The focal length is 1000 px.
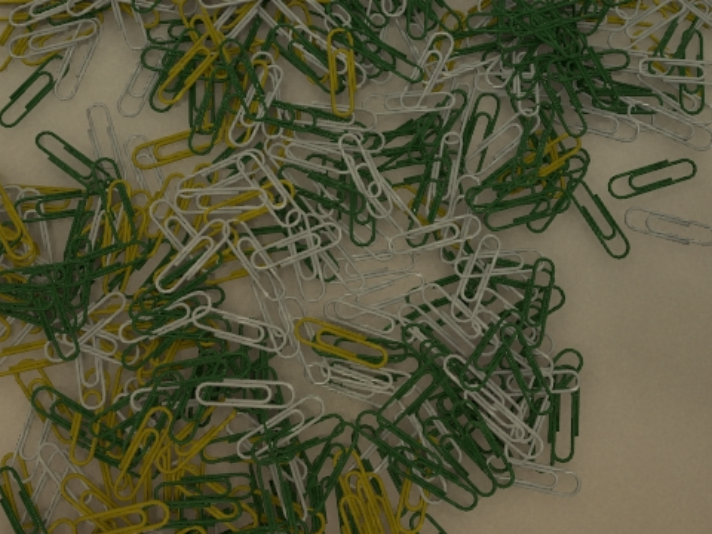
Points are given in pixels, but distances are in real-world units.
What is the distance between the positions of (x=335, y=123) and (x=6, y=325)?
0.116 meters

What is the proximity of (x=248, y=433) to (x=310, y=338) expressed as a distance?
0.033m

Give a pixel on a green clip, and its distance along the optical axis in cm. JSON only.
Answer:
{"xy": [518, 155], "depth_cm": 30.8}

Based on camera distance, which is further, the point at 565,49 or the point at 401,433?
the point at 565,49

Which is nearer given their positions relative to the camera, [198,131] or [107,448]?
[107,448]

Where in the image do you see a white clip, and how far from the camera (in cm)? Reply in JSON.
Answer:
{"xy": [275, 419], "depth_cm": 29.0}

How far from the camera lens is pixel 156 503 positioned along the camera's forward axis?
282 mm

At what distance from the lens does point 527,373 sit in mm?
298

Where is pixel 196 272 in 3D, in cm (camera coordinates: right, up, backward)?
(-4.7, -0.2, -29.5)

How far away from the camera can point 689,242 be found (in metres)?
0.309

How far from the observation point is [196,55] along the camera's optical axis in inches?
12.24

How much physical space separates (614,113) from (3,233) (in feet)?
0.627

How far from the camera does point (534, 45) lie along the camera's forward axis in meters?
0.315

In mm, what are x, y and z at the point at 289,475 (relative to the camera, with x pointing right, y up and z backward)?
(-19, -61, -292)

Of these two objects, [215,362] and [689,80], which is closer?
[215,362]

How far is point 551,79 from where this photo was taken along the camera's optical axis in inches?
12.23

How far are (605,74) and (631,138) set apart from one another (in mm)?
21

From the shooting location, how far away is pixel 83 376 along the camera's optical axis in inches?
11.53

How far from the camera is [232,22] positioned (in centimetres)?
31.4
